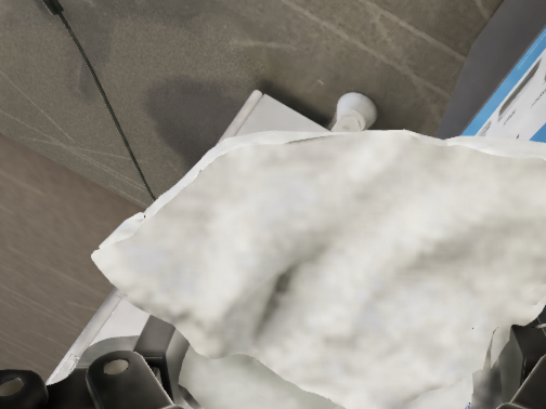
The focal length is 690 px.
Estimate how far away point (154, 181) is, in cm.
167.6
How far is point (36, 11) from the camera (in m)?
1.38
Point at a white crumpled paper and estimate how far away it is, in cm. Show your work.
Location: (390, 338)
Edge pixels: (98, 268), (542, 309)
Size in the image = √((542 - 98)² + (309 - 268)²) = 446 px
Actual size ≈ 8.9 cm
Distance = focal length × actual size / size in the image = 690 × 8.9 / 446 = 13.8 cm
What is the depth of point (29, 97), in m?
1.59
